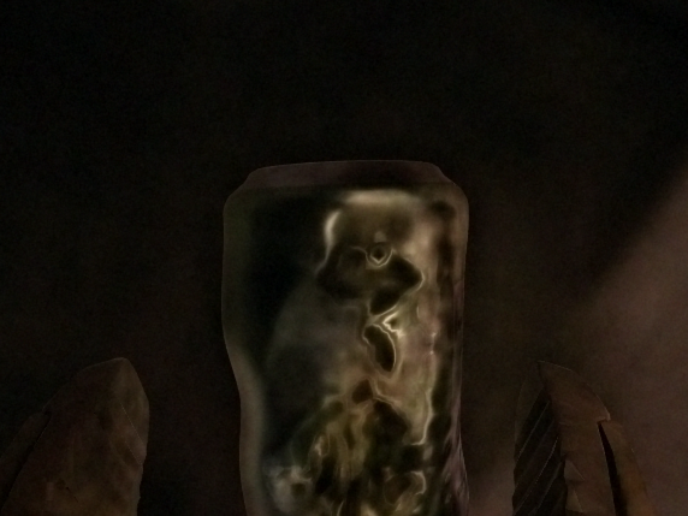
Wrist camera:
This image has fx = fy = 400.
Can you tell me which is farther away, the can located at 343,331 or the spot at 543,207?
spot at 543,207
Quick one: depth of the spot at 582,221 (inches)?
5.1
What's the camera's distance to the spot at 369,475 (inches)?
3.8
